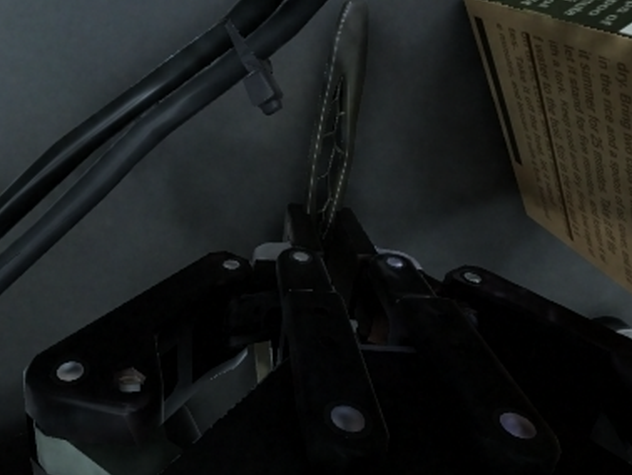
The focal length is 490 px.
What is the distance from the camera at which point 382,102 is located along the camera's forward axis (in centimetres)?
16.0

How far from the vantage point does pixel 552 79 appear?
13.8 cm

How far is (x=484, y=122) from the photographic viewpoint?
0.593 feet

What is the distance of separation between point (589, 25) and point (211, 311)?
0.107m

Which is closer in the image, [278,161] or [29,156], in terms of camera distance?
[29,156]

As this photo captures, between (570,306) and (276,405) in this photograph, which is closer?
(276,405)

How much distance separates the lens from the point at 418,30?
5.90 inches

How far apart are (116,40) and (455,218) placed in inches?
5.61

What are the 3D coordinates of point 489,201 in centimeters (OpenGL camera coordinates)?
(6.6, 1.5, -20.5)

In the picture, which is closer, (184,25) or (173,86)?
(173,86)

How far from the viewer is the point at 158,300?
0.100 metres

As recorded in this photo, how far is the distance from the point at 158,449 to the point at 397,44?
4.99 inches

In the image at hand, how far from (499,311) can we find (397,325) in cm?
2.7

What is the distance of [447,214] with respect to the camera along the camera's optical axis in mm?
201

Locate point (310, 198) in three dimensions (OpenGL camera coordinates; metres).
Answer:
(-0.003, 0.013, -0.157)

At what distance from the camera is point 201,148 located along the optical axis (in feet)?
0.474

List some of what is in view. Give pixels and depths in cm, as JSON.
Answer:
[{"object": "utensil", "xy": [355, 22], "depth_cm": 13.7}]

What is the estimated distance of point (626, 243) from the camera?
16.2 centimetres
